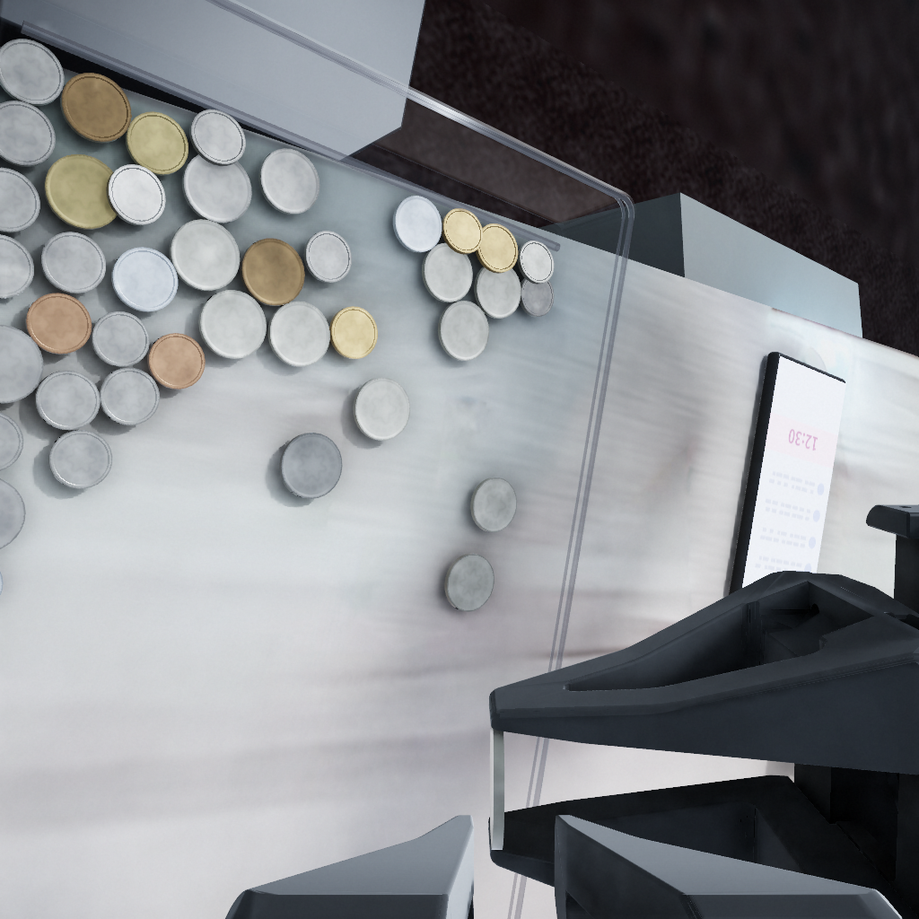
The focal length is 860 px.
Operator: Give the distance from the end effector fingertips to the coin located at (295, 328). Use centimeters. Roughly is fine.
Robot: 22
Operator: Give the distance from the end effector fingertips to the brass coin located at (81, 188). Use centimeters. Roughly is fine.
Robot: 24
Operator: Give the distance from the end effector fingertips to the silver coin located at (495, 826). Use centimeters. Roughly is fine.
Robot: 1
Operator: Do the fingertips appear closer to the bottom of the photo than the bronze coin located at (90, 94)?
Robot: yes
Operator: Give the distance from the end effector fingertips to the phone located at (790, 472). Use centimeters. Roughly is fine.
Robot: 39
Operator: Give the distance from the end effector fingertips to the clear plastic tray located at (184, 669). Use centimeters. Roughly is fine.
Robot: 19
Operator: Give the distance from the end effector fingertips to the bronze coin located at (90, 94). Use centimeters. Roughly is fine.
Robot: 25
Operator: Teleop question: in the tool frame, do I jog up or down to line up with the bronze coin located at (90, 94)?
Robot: up
